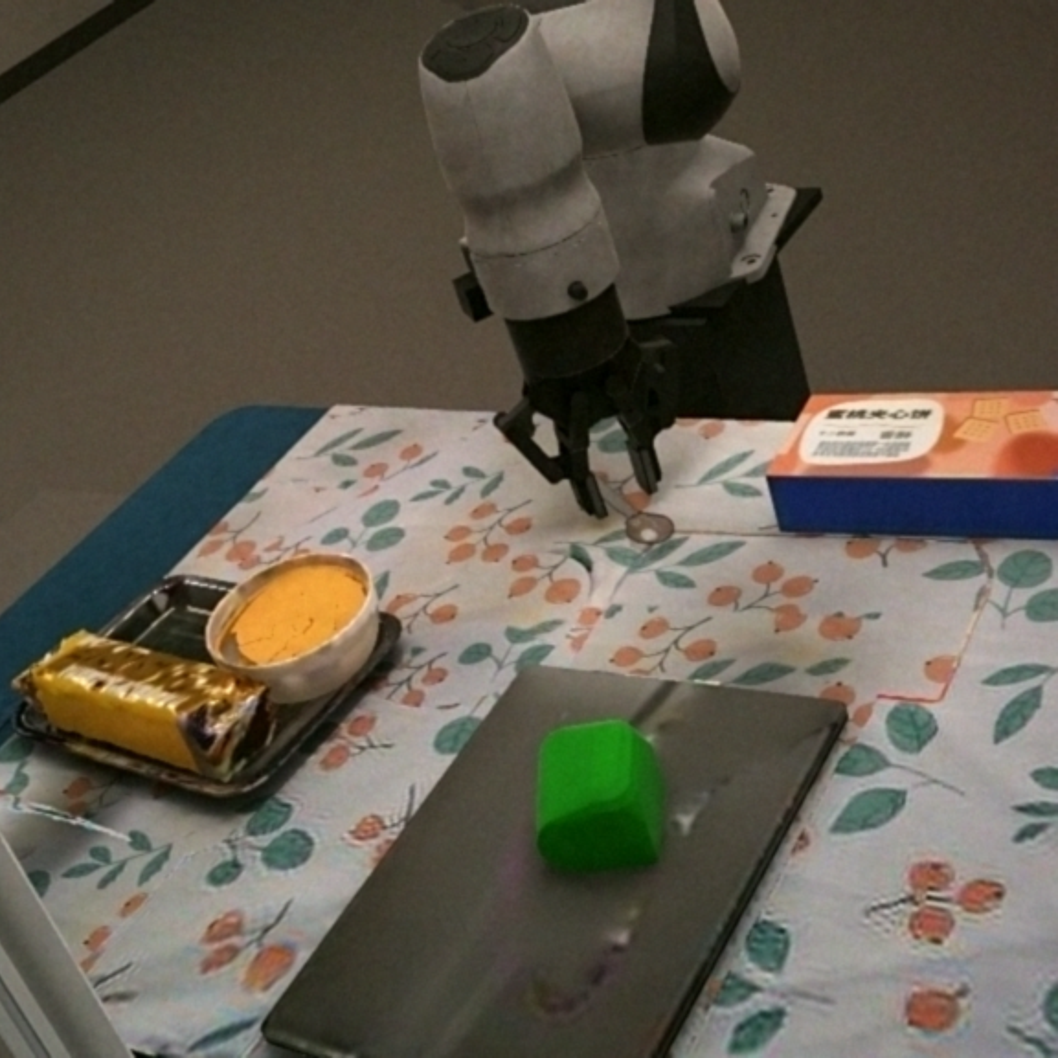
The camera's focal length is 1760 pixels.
What's the distance from my viewpoint to the yellow biscuit package near (x=175, y=706) (centimetres)? Number only. 111.7
Width across the yellow biscuit package near (x=175, y=706), please. Report lengths in centimetres. Number only. 6.8
Let me know whether the green toy block near (x=594, y=774) exceeds 2.8 cm in width. True or false? True.
Please estimate how far the green toy block near (x=594, y=774) lies from the yellow biscuit package near (x=175, y=706). Report lengths in centimetres. Number only. 31.0
